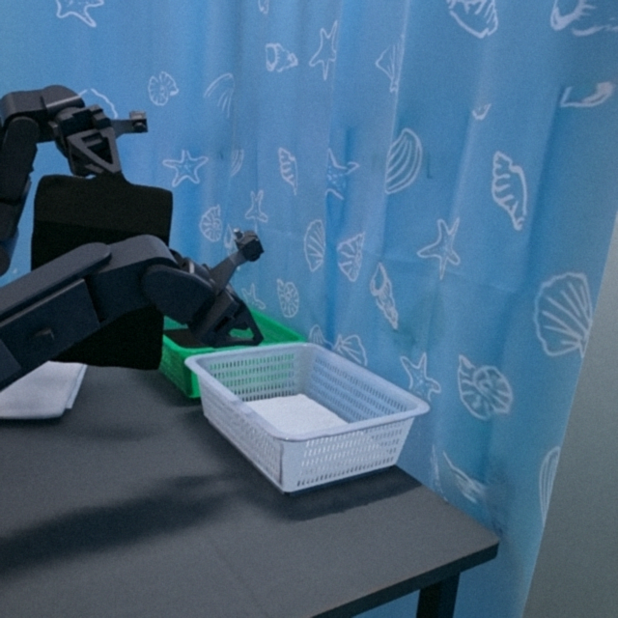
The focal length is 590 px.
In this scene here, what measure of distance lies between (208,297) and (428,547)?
39.5 centimetres

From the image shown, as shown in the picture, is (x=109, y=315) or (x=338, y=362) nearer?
(x=109, y=315)

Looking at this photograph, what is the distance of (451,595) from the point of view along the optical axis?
76.1 cm

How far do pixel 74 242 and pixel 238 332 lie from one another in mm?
569

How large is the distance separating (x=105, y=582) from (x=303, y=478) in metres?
0.28

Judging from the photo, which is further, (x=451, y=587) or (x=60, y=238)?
(x=60, y=238)

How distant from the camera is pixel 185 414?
1.02 m

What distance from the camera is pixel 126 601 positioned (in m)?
0.58

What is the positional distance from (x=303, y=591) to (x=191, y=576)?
0.12 meters

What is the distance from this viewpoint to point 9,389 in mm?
984

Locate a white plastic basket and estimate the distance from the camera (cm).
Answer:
[287,449], 75.4 cm

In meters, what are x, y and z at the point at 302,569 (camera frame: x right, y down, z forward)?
(-0.007, 0.286, 0.653)

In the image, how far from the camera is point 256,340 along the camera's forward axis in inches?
30.50

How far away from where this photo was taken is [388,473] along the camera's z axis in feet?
2.88

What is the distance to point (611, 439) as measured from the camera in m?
1.28

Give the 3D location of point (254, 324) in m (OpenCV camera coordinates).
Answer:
(-0.069, 0.020, 0.753)

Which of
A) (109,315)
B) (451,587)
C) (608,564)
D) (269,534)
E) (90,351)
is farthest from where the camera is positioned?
(608,564)

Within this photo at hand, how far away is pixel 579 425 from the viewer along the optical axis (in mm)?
1345
